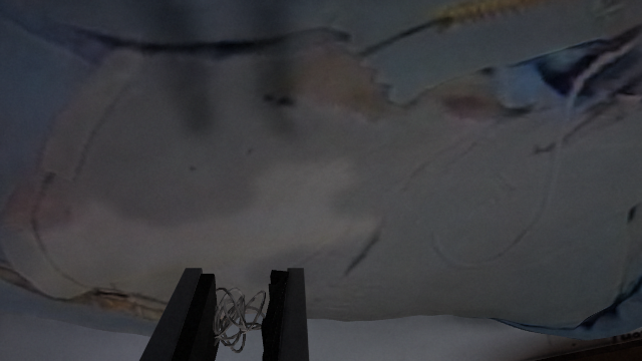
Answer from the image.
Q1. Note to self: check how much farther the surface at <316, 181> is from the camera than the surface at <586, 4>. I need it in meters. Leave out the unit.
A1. 0.043

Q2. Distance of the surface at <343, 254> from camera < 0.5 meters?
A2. yes

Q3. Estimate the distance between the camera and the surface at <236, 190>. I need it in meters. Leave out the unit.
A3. 0.178

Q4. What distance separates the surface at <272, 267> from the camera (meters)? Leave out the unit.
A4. 0.197

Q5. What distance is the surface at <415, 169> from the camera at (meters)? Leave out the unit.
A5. 0.173

